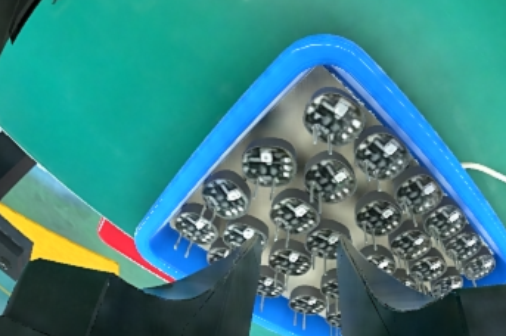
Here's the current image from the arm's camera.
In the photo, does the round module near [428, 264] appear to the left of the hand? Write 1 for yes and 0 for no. 0
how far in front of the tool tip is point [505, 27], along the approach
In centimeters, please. About 5.9cm.
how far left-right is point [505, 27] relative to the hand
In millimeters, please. About 98mm right.
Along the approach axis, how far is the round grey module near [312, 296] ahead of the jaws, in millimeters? Roughly 10mm.
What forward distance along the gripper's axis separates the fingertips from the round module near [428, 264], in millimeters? 17mm from the fingertips.
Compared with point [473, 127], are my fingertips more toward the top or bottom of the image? The fingertips are closer to the bottom edge than point [473, 127].
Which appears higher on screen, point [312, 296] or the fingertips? In the camera image, the fingertips appear higher than point [312, 296].
